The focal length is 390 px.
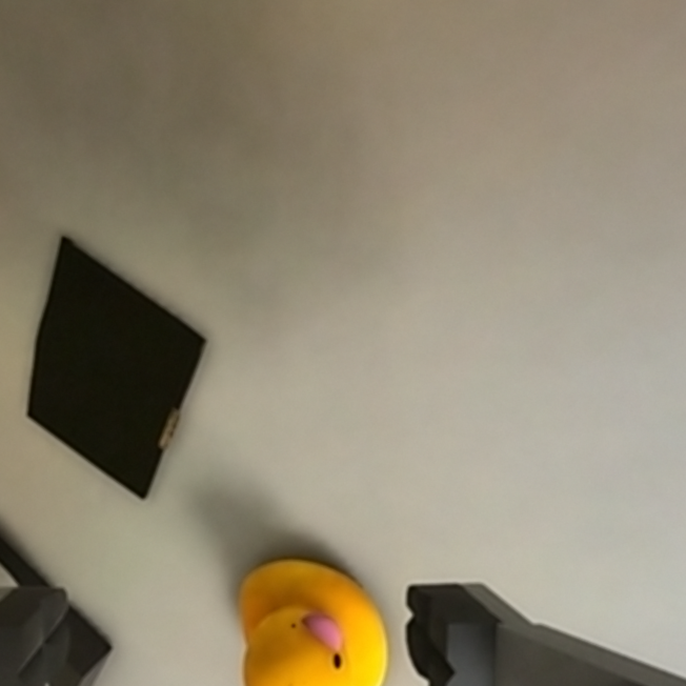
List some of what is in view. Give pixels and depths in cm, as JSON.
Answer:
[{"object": "yellow rubber duck", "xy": [316, 627], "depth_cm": 12.4}]

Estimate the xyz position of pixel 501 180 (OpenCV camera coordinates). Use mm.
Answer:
(42, -47, 161)

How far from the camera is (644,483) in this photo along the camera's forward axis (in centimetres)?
15.4

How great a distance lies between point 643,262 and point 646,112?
0.136 ft

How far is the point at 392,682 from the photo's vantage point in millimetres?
163

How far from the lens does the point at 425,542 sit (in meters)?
0.16

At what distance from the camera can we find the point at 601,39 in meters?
0.16

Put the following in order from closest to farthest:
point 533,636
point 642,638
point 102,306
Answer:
point 533,636
point 642,638
point 102,306

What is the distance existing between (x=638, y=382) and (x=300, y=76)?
157mm

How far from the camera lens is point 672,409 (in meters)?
0.15

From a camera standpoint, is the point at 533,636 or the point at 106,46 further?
the point at 106,46

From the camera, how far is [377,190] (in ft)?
0.55

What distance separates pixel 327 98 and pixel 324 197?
0.03 meters

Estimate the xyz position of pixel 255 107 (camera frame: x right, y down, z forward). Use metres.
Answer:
(-0.043, -0.088, 0.173)

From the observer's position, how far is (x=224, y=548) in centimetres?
17.5

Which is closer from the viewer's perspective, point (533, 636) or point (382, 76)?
point (533, 636)

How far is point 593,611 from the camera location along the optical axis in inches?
6.10

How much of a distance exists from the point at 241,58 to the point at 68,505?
24.3 centimetres
